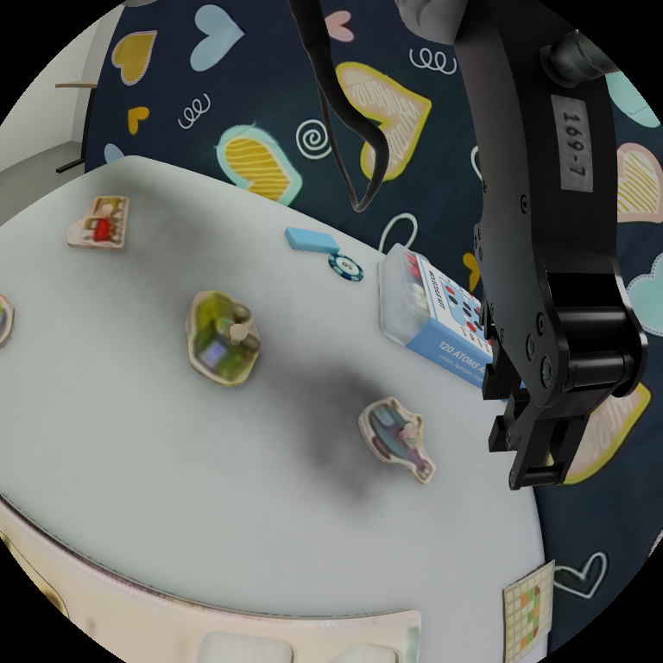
Q1. From the camera's point of view, which is nearer: the poker chip at x=347, y=269 or the clear plastic kit box at x=389, y=317?
A1. The clear plastic kit box.

Q2. The clear plastic kit box at x=389, y=317 to the blue rectangular block at x=301, y=237, how far? Round it.
A2. 0.11 m.

Q3. Now determine: the surface at x=198, y=309 or the blue rectangular block at x=301, y=237, which is farther from the camera?
A3. The blue rectangular block at x=301, y=237.

Q4. Camera-to-surface at x=160, y=151 range? Round it.
A4. 0.26 m.

Q5. How far is it from the poker chip at x=347, y=269 over to the surface at x=294, y=31? Round it.
A5. 0.29 m.

Q6. dist the surface at x=406, y=180 to the surface at x=416, y=205? Round it.
A6. 0.04 m.

Q7. Could you estimate how far the surface at x=514, y=280 is from the camera? Round it.
A7. 0.06 m.

Q8. depth of the surface at x=416, y=205
Round it.
A8. 0.31 m.

